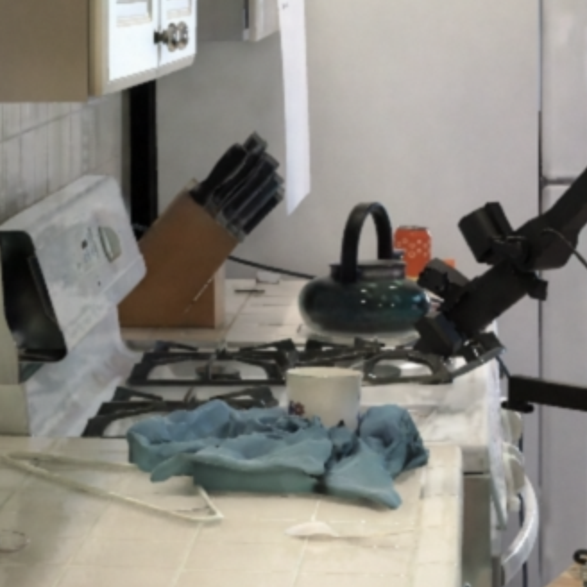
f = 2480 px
depth from camera for the green kettle at [357, 314]
3.76 meters
depth from camera for the blue cloth at [305, 466]
2.69 meters
depth from camera for the point at [385, 324]
3.77 meters
depth from camera for the stove grate at [331, 358]
3.30 meters
depth from camera for the point at [539, 178]
4.57 meters
depth from camera for the point at [13, 344]
3.01 meters
